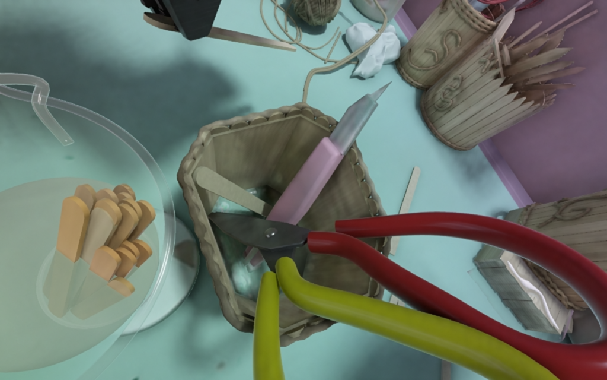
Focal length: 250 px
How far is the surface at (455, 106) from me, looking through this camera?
30.1 cm
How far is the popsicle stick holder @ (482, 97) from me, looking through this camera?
27.5 cm
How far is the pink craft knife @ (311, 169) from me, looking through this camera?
14.1 cm
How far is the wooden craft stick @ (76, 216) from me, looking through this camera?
9.2 cm
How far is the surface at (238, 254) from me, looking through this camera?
19.7 cm
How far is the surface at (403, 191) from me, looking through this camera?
28.5 cm
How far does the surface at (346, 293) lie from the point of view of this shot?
8.4 cm
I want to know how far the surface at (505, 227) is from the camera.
9.0 cm
